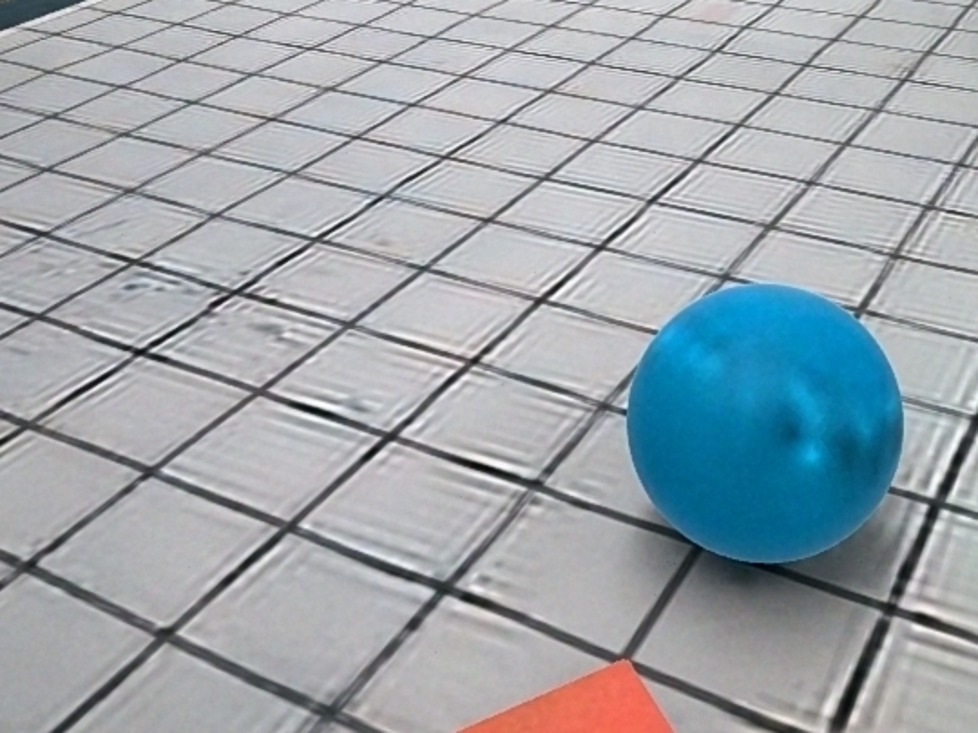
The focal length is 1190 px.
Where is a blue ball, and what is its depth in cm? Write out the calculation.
Position in the image: (727, 393)
Opposite edges: (765, 282), (765, 562)
Size in pixels = 562 − 282 = 280 px
True size ≈ 6.0 cm
Distance = focal length × true size ÷ size in pixels = 1190 × 6.0 ÷ 280 = 25.5 cm
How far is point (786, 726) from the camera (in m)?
0.240
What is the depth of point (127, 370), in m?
0.357
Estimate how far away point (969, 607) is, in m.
0.266
